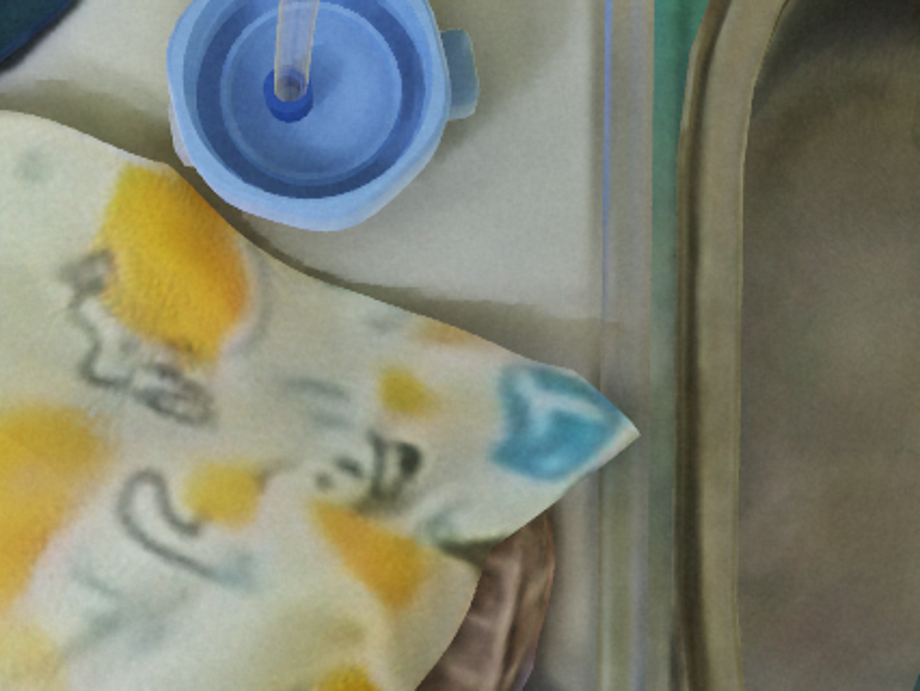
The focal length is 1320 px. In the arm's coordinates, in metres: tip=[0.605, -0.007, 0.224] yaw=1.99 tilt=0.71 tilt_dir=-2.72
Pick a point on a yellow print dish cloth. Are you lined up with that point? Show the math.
Yellow print dish cloth: at (117, 476)
Where the gripper would land if it went straight down: (380, 520)
Offset right in the image ≈ -0.058 m
Offset up in the image ≈ 0.009 m
Image right, in the arm's axes = (cos(yaw), sin(yaw)) = (cos(1.99), sin(1.99)) = (-0.407, 0.913)
Image up, in the arm's axes = (-sin(yaw), cos(yaw)) = (-0.913, -0.407)
Move = offset right × image right + offset up × image up = -0.058 × (-0.407, 0.913) + 0.009 × (-0.913, -0.407) = (0.015, -0.057) m
New position = tip + move = (0.605, -0.007) + (0.015, -0.057) = (0.620, -0.064) m
Distance to move = √(0.015² + (-0.057)²) = 0.059 m
Lined up (within 0.02 m)? 0.059 ≥ 0.02, so no
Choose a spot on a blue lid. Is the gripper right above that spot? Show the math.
Blue lid: at (314, 96)
Where the gripper would land if it went straight down: (380, 520)
Offset right in the image ≈ -0.015 m
Offset up in the image ≈ 0.096 m
Image right, in the arm's axes = (cos(yaw), sin(yaw)) = (cos(1.99), sin(1.99)) = (-0.407, 0.913)
Image up, in the arm's axes = (-sin(yaw), cos(yaw)) = (-0.913, -0.407)
Move = offset right × image right + offset up × image up = -0.015 × (-0.407, 0.913) + 0.096 × (-0.913, -0.407) = (-0.082, -0.053) m
New position = tip + move = (0.605, -0.007) + (-0.082, -0.053) = (0.523, -0.060) m
Distance to move = √((-0.082)² + (-0.053)²) = 0.098 m
Lined up (within 0.02 m)? 0.098 ≥ 0.02, so no
